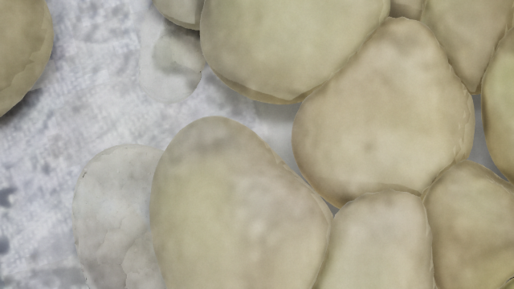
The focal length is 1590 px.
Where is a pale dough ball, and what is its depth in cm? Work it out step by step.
Location: (236, 182)
Endpoints: (149, 202), (325, 202)
Apparent size = 325 - 149 = 176 px
Real size ≈ 6.2 cm
Distance = focal length * real size / apparent size = 1590 * 6.2 / 176 = 56.0 cm
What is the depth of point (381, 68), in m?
0.555
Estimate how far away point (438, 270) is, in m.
0.554
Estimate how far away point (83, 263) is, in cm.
59.6
